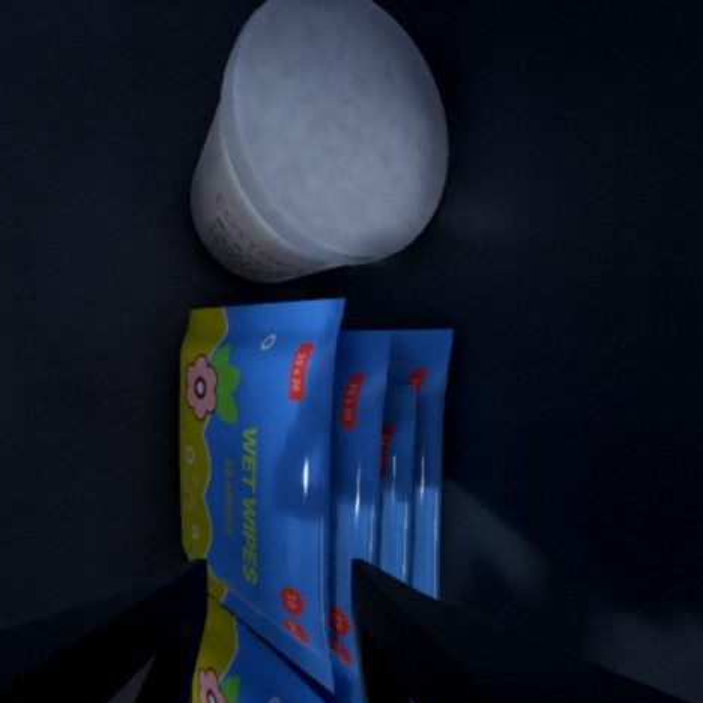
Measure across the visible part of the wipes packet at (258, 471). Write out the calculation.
Physical size ≈ 12.8 cm
Opposite edges: (254, 630), (263, 303)
Size in the image = √((263 - 254)² + (630 - 303)²) = 327 px
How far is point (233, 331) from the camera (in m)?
0.145
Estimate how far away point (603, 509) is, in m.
0.089
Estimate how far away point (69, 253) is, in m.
0.147
